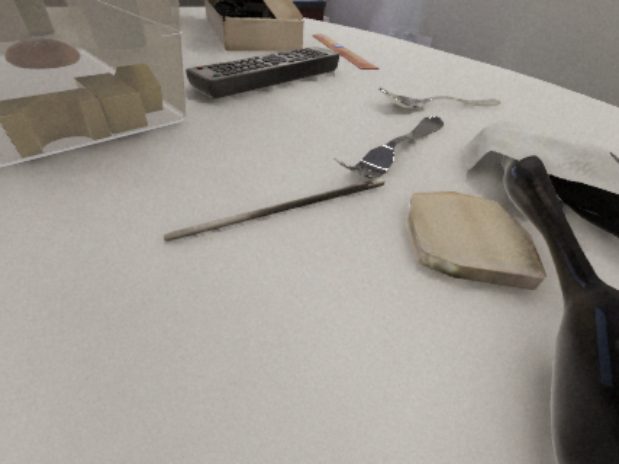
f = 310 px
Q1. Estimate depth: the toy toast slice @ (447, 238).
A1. 0.174 m

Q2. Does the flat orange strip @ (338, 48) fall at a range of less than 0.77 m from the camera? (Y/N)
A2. Y

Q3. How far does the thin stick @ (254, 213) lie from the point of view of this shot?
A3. 0.188 m

